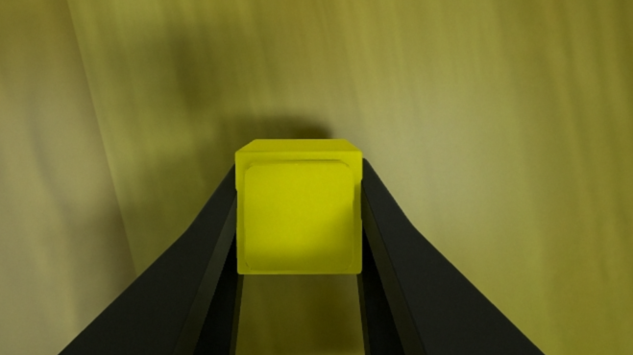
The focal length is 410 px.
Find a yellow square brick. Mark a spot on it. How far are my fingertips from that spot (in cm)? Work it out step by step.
Where the fingertips would meet: pixel (299, 174), depth ≈ 12.1 cm
Yellow square brick: pixel (280, 199), depth ≈ 9.8 cm
Ahead = object depth - fingertip depth = 9.8 - 12.1 = -2.3 cm
Right of the fingertips ≈ -0.4 cm
Down from the fingertips ≈ 0.4 cm
Distance = √(ahead² + right² + down²) = √((-2.3)² + (-0.4)² + 0.4²) = 2.4 cm
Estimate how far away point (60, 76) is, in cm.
15.3
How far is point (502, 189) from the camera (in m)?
0.158
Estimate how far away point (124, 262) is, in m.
0.159
